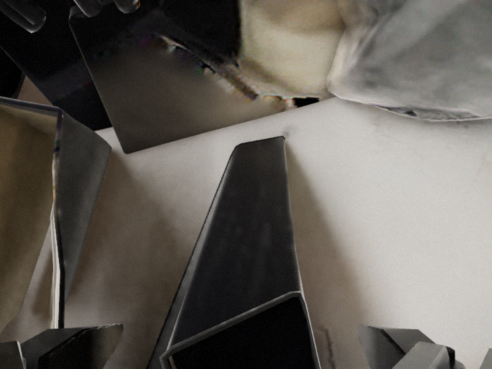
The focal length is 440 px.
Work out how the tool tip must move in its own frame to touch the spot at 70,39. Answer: left by 6.4 inches / up by 7.6 inches / forward by 8.0 inches
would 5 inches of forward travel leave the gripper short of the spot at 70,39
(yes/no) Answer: yes
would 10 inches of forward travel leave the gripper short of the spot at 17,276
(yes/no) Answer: no
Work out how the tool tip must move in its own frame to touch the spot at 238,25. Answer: left by 0.6 inches / up by 7.8 inches / forward by 7.3 inches
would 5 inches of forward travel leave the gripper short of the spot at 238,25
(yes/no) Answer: yes
